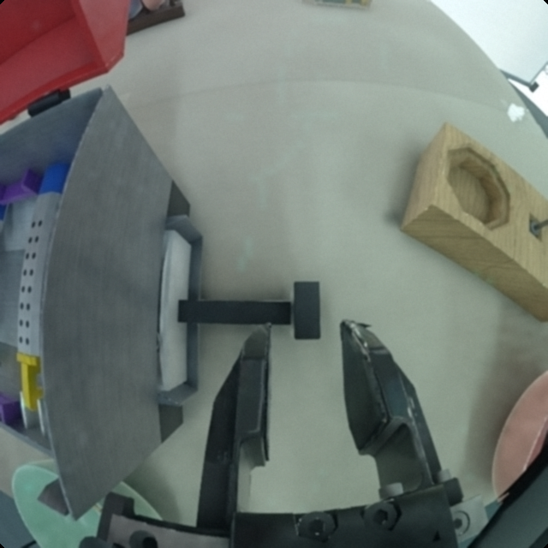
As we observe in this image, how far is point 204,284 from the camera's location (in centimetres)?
15.2

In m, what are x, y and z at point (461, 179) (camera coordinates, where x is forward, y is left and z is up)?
(0.139, -0.125, 0.063)

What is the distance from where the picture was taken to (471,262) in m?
0.139

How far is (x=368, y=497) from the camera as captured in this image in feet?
0.403

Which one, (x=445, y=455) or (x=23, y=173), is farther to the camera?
(x=445, y=455)

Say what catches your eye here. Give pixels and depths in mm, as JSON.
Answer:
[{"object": "tool block", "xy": [453, 210], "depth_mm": 114}]

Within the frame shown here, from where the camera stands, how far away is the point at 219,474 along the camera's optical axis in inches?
1.98

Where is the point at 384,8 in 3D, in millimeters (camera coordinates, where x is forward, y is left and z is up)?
(227, -164, 397)

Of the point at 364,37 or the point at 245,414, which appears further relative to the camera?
the point at 364,37

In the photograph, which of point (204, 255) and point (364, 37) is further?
point (364, 37)

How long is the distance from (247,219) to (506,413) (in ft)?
0.803

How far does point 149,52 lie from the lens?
0.204 meters

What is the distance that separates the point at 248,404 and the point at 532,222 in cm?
19.7

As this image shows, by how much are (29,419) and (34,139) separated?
4.96 inches

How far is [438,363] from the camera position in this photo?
14.0 centimetres

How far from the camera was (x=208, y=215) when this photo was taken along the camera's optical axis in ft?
0.526

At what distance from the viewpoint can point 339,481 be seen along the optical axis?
0.127 m

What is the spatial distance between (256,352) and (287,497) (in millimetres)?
126
